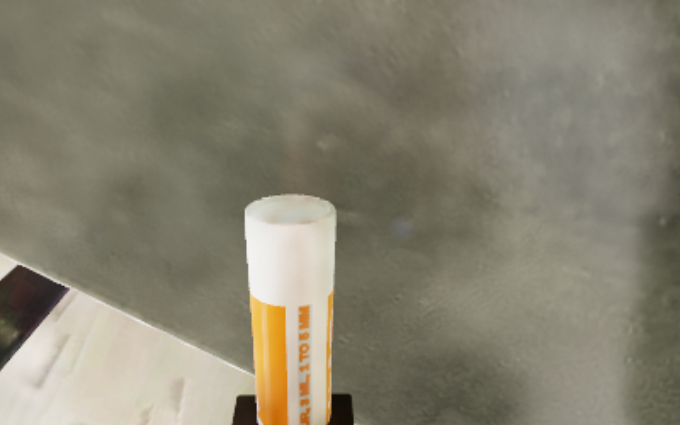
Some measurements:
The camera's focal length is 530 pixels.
<question>Farther one, the orange marker located at 305,320 or the surface at 208,172?</question>
<answer>That's the surface at 208,172.</answer>
<question>Determine whether the surface at 621,291 or the surface at 407,106 is closer to the camera.</question>
<answer>The surface at 407,106.</answer>
<question>Which is closer to where the photo was taken from, the surface at 631,369 or the surface at 323,194?</question>
<answer>The surface at 323,194 is closest.</answer>
<question>Who's closer to the camera, the surface at 279,164 or the surface at 446,410?</question>
<answer>The surface at 279,164.</answer>
